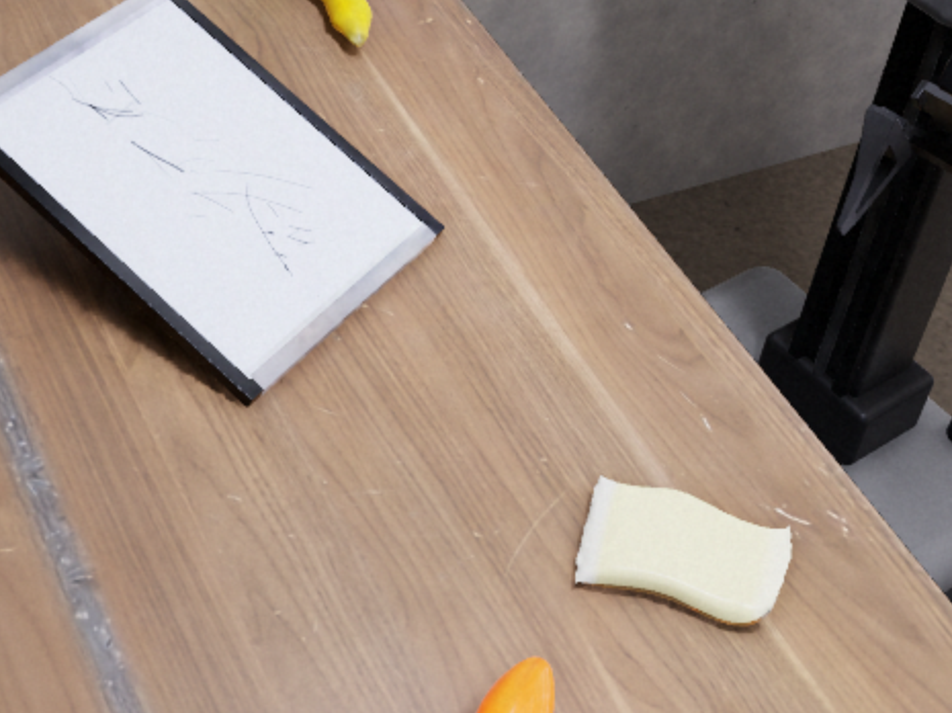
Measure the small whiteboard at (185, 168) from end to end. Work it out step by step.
Real size ≈ 27.8 cm
Edges: (53, 44), (347, 319)
Apparent size = √((347 − 53)² + (319 − 44)²) = 403 px
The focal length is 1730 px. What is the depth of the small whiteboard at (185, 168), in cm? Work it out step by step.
Depth = focal length × real size ÷ apparent size = 1730 × 27.8 ÷ 403 = 119.3 cm
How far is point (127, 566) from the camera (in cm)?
97.7
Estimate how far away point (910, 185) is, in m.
1.75
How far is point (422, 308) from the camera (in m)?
1.16
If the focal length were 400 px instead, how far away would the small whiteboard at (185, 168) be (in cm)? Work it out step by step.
Depth = focal length × real size ÷ apparent size = 400 × 27.8 ÷ 403 = 27.6 cm
